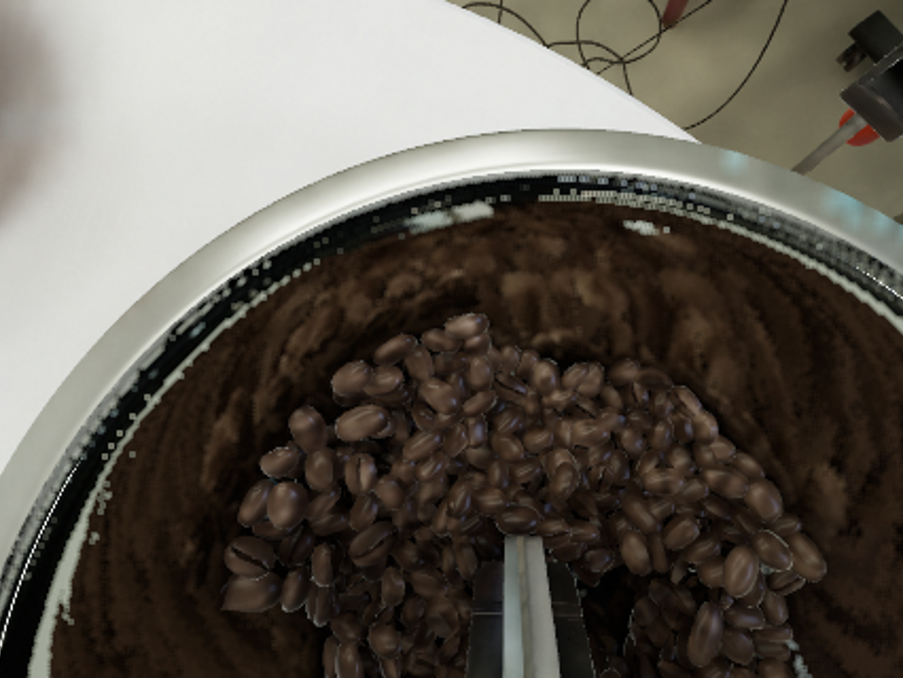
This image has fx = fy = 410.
> From the hand camera, give point x=191, y=193's vertical offset from the gripper centerline.
up 0.095 m
> From the hand camera, give point x=168, y=126's vertical offset from the gripper centerline.
up 0.120 m
> From the hand camera, give point x=56, y=39's vertical offset from the gripper centerline.
up 0.154 m
> how far left-right is point x=56, y=39 relative to the hand
left 0.182 m
